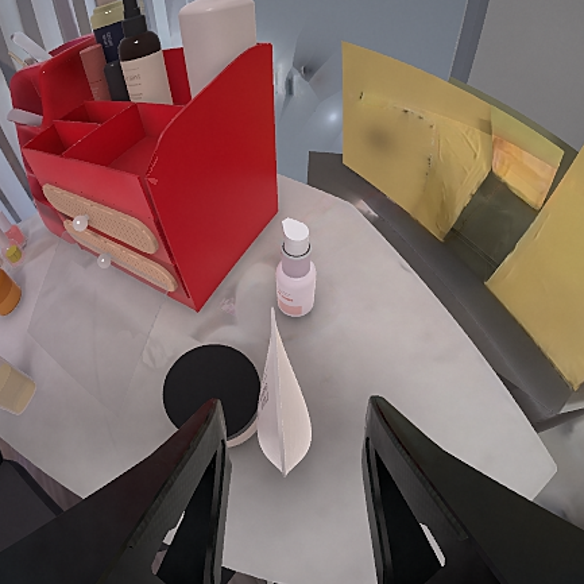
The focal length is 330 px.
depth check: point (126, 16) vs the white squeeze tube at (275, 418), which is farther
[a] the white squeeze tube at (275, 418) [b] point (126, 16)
[b] point (126, 16)
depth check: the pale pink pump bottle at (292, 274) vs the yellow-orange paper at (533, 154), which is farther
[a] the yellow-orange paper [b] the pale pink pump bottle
[a] the yellow-orange paper
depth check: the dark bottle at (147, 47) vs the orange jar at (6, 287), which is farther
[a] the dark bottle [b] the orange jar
[b] the orange jar
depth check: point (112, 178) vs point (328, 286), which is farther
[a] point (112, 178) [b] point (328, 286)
[b] point (328, 286)
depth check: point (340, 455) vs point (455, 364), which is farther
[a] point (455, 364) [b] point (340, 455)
[a] point (455, 364)
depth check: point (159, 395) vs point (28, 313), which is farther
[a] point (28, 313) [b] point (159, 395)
[a] point (28, 313)
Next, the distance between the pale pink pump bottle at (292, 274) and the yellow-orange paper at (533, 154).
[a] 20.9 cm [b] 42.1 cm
[b] 42.1 cm
